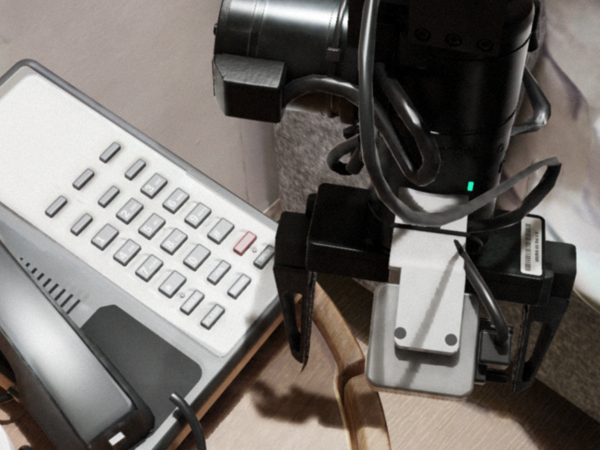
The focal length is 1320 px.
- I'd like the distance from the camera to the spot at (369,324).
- Approx. 140.2 cm
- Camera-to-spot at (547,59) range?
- Approx. 92.0 cm
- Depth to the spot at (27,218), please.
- Approx. 69.9 cm
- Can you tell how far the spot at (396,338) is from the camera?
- Approx. 50.9 cm
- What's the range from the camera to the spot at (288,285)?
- Approx. 61.3 cm
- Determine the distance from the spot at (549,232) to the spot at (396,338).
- Approx. 53.6 cm
